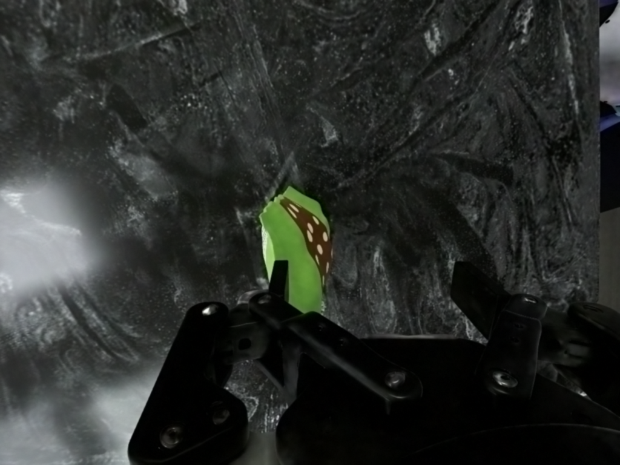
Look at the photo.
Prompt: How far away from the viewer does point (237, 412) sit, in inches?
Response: 2.8 in

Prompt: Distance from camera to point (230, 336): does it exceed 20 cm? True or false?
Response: false

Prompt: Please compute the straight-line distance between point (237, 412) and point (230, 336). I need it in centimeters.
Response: 4.4 cm

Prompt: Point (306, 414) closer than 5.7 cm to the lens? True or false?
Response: false

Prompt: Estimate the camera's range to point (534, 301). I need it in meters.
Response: 0.118 m

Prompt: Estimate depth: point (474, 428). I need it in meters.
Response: 0.069 m

